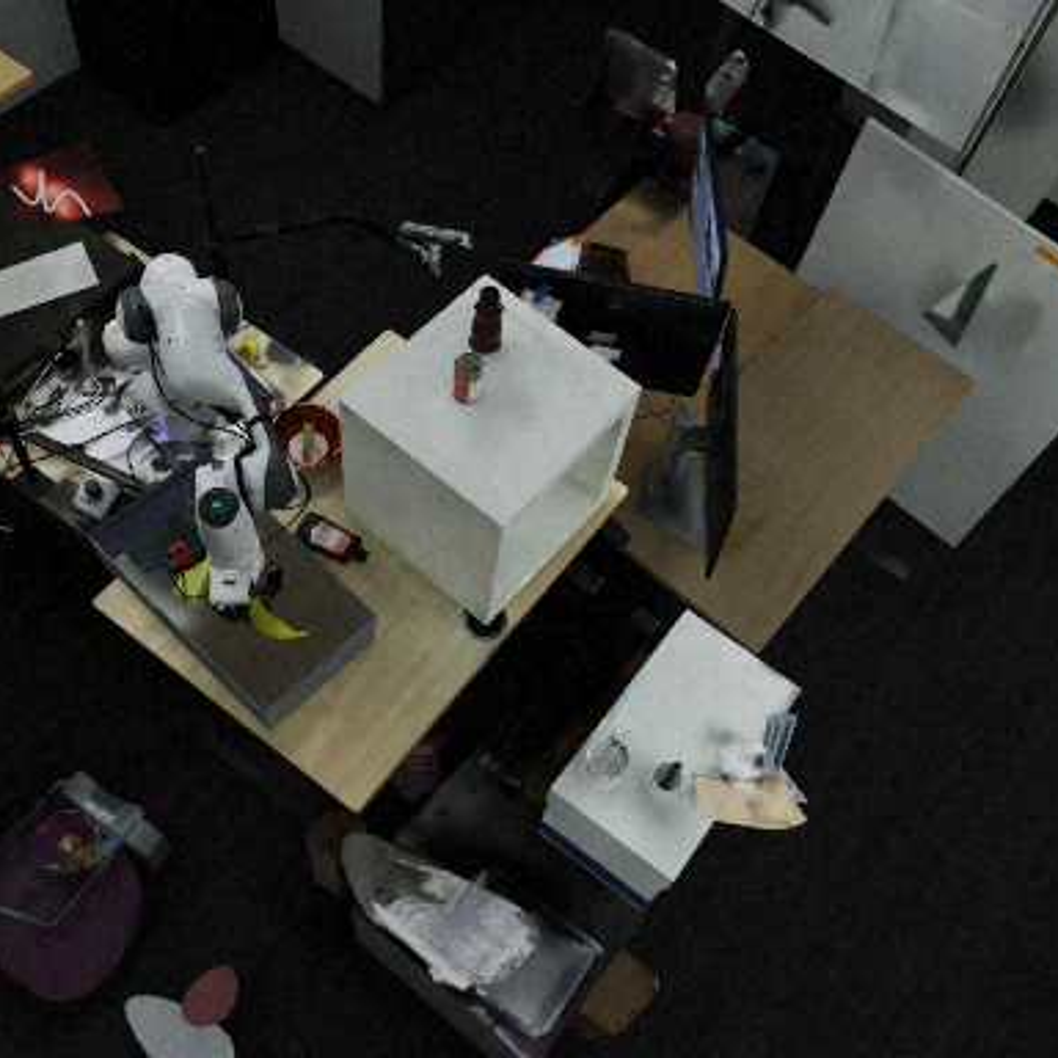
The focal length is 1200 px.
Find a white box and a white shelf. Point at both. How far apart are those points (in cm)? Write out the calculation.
White box: at (690, 714), depth ≈ 246.5 cm
White shelf: at (425, 467), depth ≈ 211.9 cm
Offset across the image ≈ 70.2 cm
Depth offset = 246.5 - 211.9 = 34.6 cm
Total distance = √(offset across the image² + depth offset²) = √(70.2² + 34.6²) = 78.3 cm
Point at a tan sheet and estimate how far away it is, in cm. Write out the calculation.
Pixel: (772, 805)
Edges: (700, 799), (796, 802)
Apparent size = √((796 - 700)² + (802 - 799)²) = 96 px
True size ≈ 18.9 cm
Distance from the camera = focal length · true size / apparent size = 1200 · 18.9 / 96 = 236.2 cm
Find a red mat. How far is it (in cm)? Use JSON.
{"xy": [95, 191], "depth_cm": 299.2}
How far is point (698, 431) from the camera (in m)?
2.73
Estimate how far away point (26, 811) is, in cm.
313.9
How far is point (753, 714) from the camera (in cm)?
248.3
